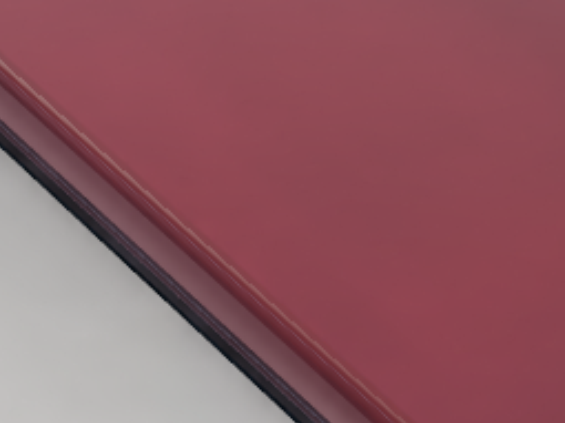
The depth of pixel x=43, y=379 is 10 in.
Relative to the camera, pixel x=100, y=328 sits at a depth of 10 in.
The depth of pixel x=185, y=308 is 10 in.
Pixel x=156, y=382 lies at roughly 10 in from the camera.
Pixel x=173, y=335 sits 10 in from the camera.
The z-distance from the camera to pixel x=78, y=342 is 10 in.
